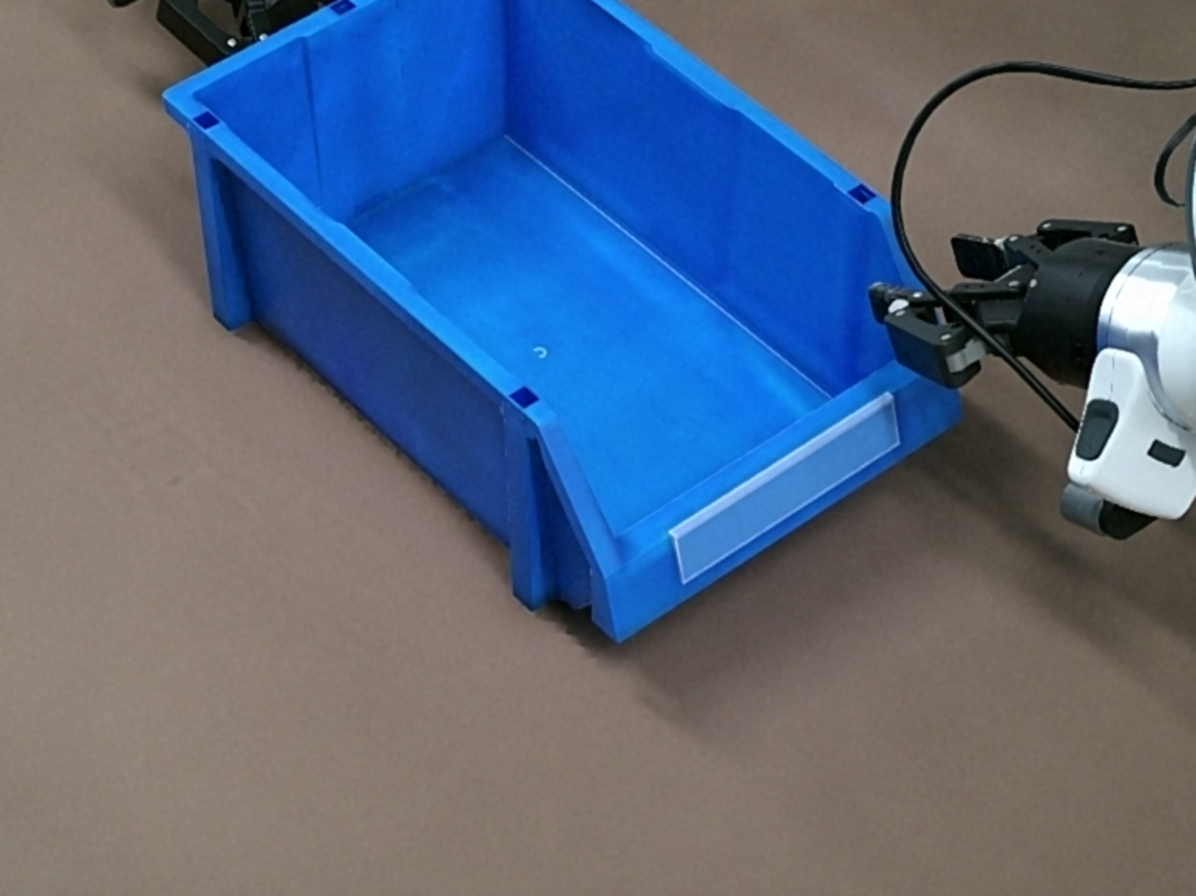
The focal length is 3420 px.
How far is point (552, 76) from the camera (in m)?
2.01
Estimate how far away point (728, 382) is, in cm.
192.5
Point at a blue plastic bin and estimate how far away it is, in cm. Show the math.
Location: (566, 269)
Edge pixels: (296, 23), (822, 511)
Size in pixels = sqrt((822 - 296)**2 + (511 - 23)**2) = 718 px
Physical size ~ 41.2 cm
Distance = focal length * physical size / size in pixels = 3420 * 41.2 / 718 = 196.2 cm
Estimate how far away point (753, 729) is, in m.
1.75
